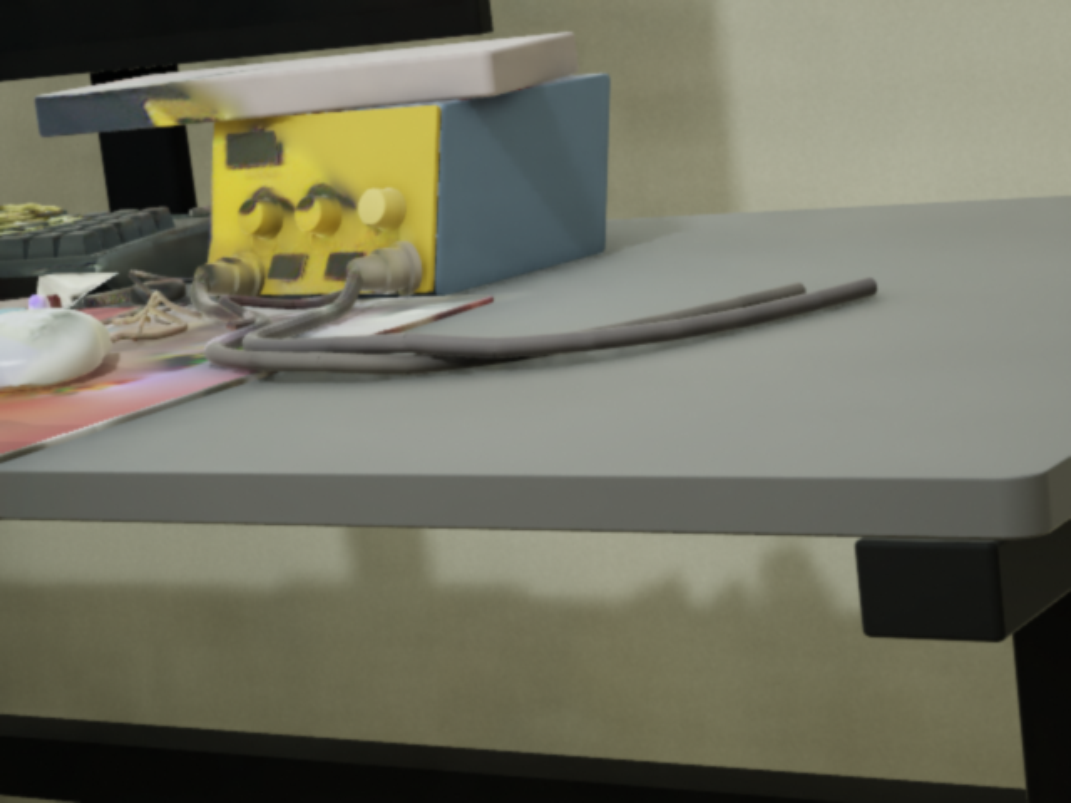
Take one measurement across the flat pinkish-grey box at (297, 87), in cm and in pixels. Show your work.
Actual size ~ 28.0 cm
Edges: (36, 114), (577, 59)
Apparent size = sqrt((577 - 36)**2 + (114 - 59)**2) = 544 px
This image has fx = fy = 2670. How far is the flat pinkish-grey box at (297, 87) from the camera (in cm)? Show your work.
Distance from the camera = focal length * actual size / apparent size = 2670 * 28.0 / 544 = 137.4 cm
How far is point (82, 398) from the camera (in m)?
1.067
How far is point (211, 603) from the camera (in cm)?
214.8
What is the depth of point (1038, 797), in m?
0.837
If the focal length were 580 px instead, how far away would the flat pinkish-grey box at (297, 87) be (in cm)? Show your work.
Distance from the camera = focal length * actual size / apparent size = 580 * 28.0 / 544 = 29.9 cm
